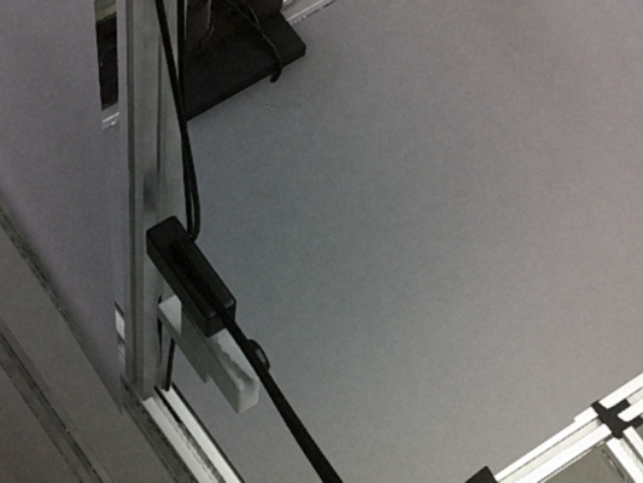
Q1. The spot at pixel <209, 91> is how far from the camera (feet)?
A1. 5.7 feet.

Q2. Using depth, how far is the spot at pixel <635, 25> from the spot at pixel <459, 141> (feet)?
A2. 0.7 feet.

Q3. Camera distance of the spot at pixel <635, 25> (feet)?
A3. 5.9 feet.

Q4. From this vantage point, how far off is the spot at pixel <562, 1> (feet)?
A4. 6.0 feet.

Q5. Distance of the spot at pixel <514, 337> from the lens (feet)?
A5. 5.5 feet.

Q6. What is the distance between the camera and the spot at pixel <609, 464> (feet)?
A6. 5.3 feet.

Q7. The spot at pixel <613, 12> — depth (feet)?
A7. 5.9 feet.

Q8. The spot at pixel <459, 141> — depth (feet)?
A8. 5.7 feet.

